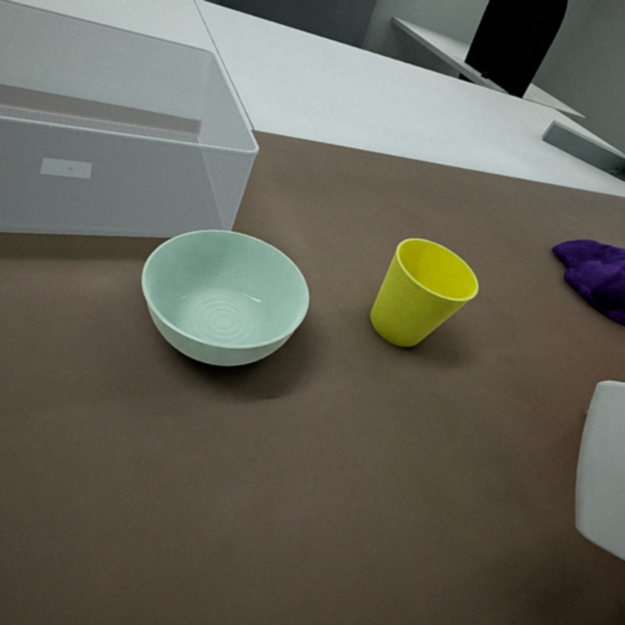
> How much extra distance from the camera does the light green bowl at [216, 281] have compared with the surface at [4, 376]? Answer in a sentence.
My estimate is 0.094 meters.
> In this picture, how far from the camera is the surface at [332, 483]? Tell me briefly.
Estimated at 0.248 meters.
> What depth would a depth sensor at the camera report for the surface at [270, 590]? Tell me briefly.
About 0.200 meters.
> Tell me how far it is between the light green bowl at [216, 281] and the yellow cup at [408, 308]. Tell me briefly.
About 0.169 meters apart.
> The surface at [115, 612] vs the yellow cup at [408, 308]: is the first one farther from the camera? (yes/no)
No
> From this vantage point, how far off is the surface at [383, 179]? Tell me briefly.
Close to 0.599 meters.
